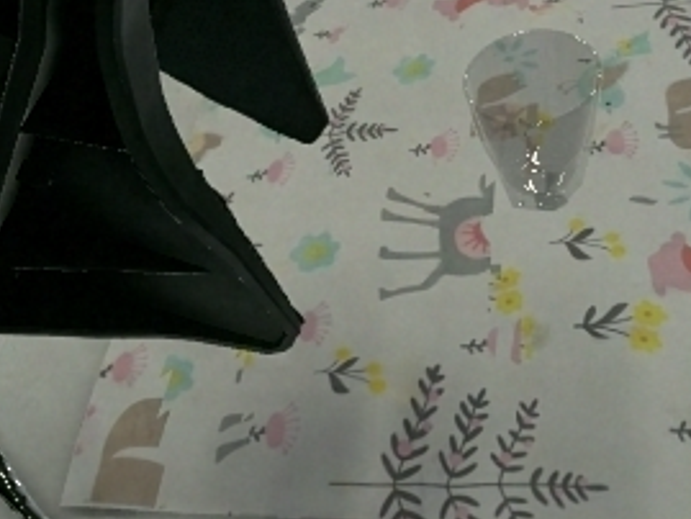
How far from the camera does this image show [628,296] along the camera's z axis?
331mm

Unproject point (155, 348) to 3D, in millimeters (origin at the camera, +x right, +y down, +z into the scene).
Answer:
(-96, 48, 394)

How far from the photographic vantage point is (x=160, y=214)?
17.0cm

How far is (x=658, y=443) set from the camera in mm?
289

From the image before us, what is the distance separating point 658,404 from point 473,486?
88 mm

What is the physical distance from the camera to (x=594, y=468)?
0.29 meters

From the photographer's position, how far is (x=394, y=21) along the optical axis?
49.6 centimetres

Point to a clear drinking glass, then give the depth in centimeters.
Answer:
[556, 75], 35.4 centimeters

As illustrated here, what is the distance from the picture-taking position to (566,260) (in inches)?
13.88

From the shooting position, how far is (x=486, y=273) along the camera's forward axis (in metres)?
0.36

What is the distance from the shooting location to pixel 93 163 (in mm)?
159

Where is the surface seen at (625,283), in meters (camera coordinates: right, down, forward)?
(0.136, 0.012, 0.335)
